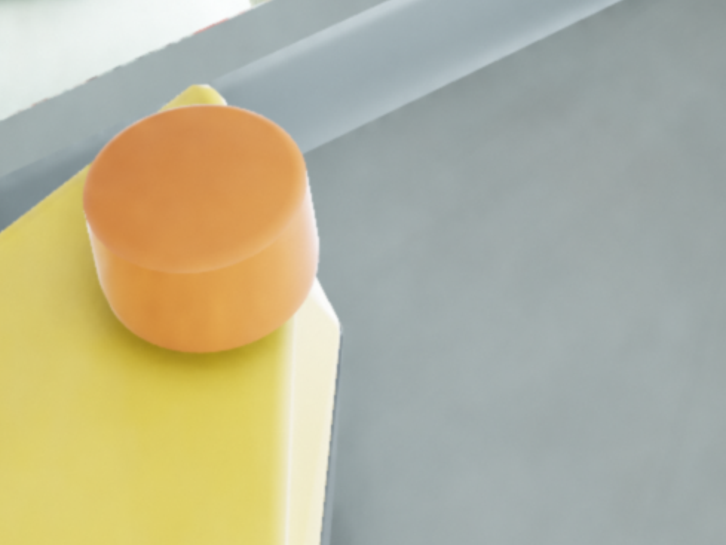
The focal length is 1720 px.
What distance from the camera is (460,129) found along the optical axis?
0.50 metres

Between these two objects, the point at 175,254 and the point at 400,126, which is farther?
the point at 400,126

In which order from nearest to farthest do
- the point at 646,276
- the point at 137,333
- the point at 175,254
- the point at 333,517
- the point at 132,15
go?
the point at 175,254 → the point at 137,333 → the point at 333,517 → the point at 646,276 → the point at 132,15

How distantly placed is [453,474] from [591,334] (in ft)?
0.19

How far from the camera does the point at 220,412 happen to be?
0.31 meters

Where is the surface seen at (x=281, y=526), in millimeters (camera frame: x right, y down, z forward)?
(-14, 45, 302)

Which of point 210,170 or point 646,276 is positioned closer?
point 210,170

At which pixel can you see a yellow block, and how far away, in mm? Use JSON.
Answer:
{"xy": [63, 385], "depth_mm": 311}

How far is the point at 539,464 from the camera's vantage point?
439 millimetres

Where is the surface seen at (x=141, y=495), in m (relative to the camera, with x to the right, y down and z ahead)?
(-0.039, 0.039, 0.301)

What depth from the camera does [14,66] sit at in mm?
531

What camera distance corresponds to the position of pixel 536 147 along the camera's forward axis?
1.625 ft

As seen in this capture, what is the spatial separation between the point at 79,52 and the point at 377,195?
0.377ft

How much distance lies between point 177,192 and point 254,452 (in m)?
0.05

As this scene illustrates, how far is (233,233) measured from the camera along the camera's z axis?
290 millimetres

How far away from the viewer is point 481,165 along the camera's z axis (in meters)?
0.49

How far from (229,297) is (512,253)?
0.619ft

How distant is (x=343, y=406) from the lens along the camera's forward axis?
0.44 m
